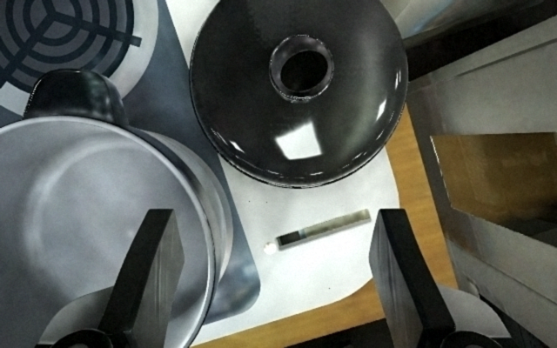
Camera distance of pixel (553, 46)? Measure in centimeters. I'd estimate 44.8 cm.
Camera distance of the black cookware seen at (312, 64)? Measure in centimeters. I'd estimate 16.5 cm.
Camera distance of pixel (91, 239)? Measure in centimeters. I'd estimate 20.9 cm.
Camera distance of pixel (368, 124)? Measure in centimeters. I'd estimate 18.4 cm.
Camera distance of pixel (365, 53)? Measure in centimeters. I'd estimate 18.0 cm.
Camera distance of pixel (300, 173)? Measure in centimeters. I'd estimate 18.9 cm.
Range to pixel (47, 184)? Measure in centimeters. Its depth is about 20.6 cm.
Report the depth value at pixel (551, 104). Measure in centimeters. Roughly 48.4 cm from the viewpoint.
